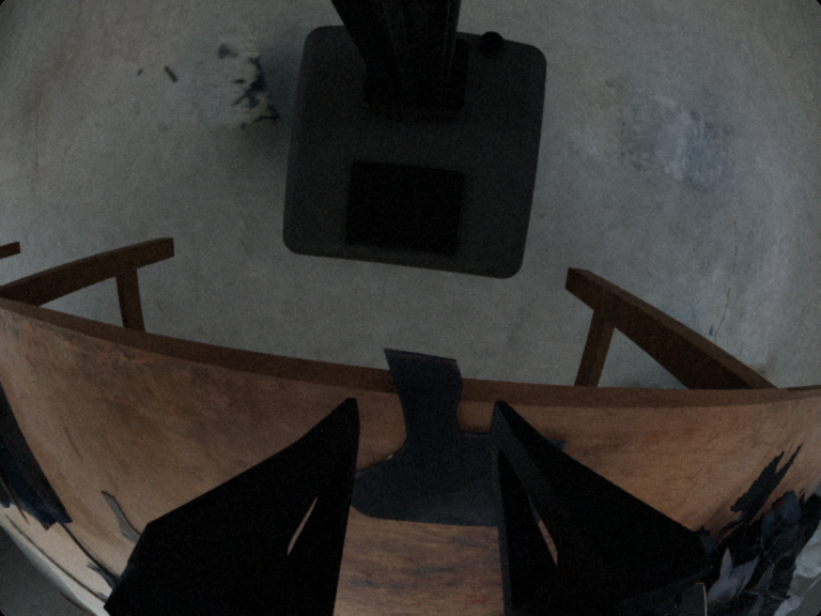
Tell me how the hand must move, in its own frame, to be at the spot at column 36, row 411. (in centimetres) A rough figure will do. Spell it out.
thirty-two centimetres to the left, seven centimetres down, one centimetre forward
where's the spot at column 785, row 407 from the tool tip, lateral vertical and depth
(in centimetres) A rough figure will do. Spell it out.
twenty-four centimetres to the right, four centimetres down, one centimetre forward
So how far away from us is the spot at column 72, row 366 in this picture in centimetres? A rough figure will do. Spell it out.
fourteen centimetres
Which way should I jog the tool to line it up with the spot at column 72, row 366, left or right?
left
